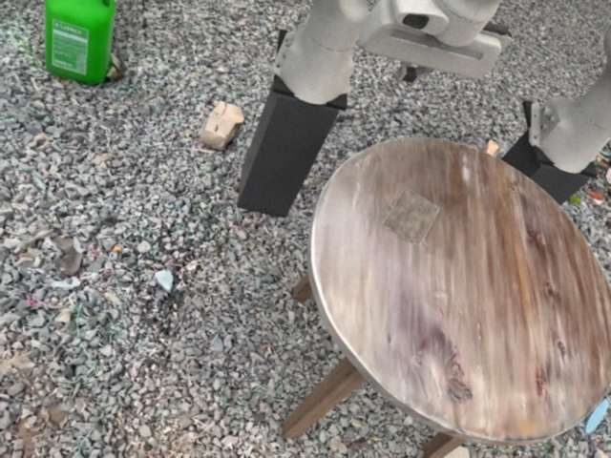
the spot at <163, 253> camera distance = 1.55 meters
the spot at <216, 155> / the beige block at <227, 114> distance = 0.14 meters
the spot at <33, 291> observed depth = 1.39 meters
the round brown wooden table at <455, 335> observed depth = 1.01 meters
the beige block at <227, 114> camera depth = 1.82 meters
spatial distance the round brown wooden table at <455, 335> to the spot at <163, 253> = 0.82 meters
